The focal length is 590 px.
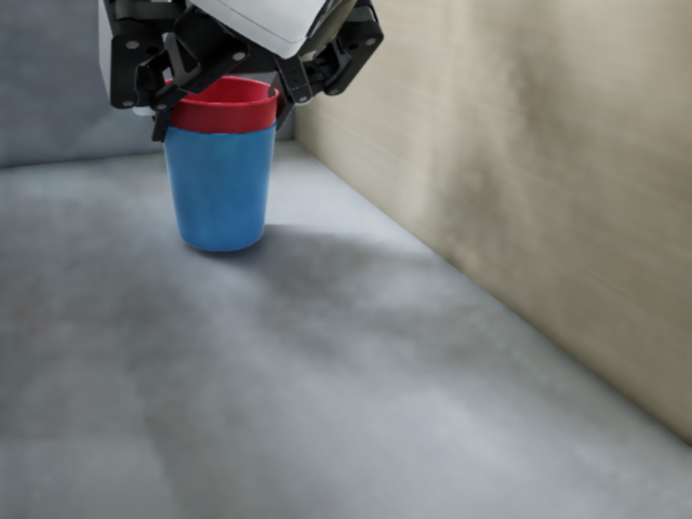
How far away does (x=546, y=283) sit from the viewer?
316 mm

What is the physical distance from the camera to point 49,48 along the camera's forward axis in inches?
17.69

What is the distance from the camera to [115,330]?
0.305 metres

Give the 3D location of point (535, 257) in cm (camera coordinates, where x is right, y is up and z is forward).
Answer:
(10.3, 0.1, 32.0)

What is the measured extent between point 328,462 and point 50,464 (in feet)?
0.354

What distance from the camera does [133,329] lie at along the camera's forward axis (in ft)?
1.008

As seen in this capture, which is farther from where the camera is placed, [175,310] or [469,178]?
[469,178]

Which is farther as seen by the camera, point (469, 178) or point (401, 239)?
point (401, 239)

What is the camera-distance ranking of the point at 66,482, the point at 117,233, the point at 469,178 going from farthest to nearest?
the point at 117,233 > the point at 469,178 > the point at 66,482

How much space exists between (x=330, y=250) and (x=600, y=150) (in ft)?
0.605

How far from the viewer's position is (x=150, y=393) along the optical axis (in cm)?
26.7

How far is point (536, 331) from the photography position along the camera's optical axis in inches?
12.93

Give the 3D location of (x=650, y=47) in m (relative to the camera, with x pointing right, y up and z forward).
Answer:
(0.124, 0.087, 0.241)

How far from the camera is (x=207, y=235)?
0.371 m

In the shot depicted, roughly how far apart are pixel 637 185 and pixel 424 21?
179 millimetres

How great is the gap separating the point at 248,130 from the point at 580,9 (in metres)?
0.183

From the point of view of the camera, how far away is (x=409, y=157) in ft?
1.347
